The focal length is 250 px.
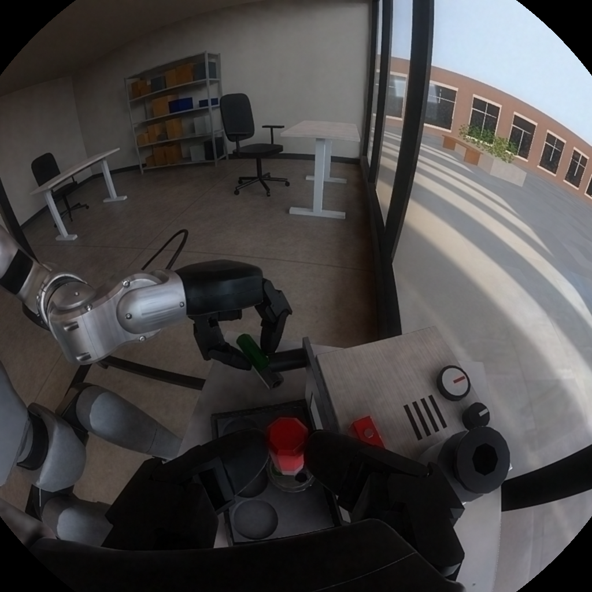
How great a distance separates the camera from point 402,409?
0.542ft

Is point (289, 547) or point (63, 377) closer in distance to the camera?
point (289, 547)

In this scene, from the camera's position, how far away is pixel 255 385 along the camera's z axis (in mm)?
303

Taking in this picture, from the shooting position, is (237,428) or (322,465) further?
(237,428)

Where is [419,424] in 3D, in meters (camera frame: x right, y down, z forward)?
(0.091, 0.094, 0.155)

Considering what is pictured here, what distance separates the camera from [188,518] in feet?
0.154

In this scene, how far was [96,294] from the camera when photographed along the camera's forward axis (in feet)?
0.511

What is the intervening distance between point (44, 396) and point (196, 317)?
1.614 m

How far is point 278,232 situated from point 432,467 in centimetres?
199.2

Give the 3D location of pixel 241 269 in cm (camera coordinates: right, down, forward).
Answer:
(-5.0, -2.5, 22.9)

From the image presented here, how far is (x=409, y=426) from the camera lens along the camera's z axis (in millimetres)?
155

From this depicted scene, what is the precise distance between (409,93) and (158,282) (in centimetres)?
129.0

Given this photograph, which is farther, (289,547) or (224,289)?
(224,289)

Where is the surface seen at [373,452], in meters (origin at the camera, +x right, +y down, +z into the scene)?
(0.029, 0.058, 0.079)

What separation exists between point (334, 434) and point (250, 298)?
6.12 inches

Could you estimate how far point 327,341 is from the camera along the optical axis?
1.238m

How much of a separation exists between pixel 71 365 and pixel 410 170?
7.122 ft

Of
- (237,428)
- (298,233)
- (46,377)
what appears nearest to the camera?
(237,428)

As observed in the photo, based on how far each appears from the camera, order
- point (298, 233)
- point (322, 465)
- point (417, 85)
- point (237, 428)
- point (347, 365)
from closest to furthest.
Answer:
1. point (322, 465)
2. point (347, 365)
3. point (237, 428)
4. point (417, 85)
5. point (298, 233)

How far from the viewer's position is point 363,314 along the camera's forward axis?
1.364m

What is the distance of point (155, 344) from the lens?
3.939ft

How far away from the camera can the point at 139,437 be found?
36.9 cm

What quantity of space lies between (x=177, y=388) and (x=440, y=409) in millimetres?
1140
